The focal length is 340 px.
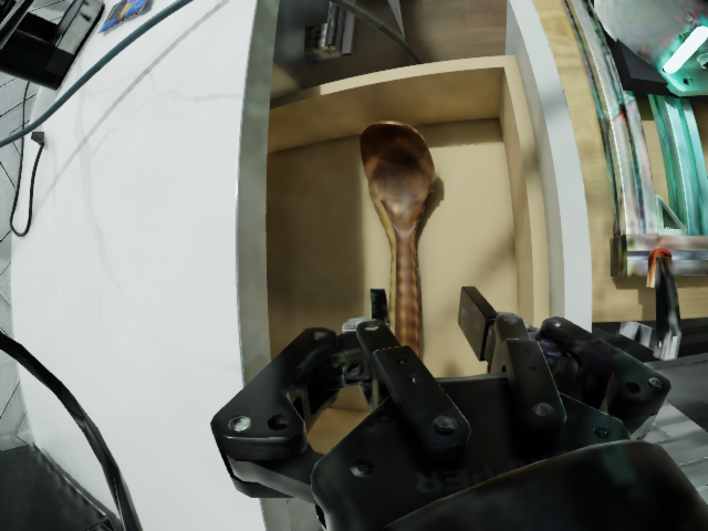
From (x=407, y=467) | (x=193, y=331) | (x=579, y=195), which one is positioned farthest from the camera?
(x=193, y=331)

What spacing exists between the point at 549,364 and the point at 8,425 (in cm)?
82.9

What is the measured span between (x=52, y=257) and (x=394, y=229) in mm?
418

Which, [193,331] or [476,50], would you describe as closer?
[193,331]

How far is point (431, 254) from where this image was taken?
34.7 cm

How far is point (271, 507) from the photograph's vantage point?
187mm

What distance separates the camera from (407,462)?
6.3 cm

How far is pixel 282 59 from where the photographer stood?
25.8 cm

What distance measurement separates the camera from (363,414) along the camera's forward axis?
1.192 feet

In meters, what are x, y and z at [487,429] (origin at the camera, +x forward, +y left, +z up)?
(0.071, -0.032, -0.040)

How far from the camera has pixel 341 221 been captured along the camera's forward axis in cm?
38.4

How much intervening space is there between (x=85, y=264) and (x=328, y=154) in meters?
0.30

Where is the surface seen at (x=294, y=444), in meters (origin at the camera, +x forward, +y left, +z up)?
(0.070, 0.014, -0.042)

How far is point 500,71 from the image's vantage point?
233 mm

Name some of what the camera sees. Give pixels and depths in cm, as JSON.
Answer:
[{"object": "power cord", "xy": [39, 136], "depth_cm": 32.8}, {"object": "dark brown wooden ladle", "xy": [413, 173], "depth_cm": 33.4}, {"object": "dark cable", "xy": [86, 77], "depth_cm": 20.9}, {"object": "blue packet", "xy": [115, 11], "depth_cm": 26.7}]

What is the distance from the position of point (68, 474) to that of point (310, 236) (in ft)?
1.81

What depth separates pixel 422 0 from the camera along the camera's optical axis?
1.05 metres

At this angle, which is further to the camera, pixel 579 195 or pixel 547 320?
pixel 579 195
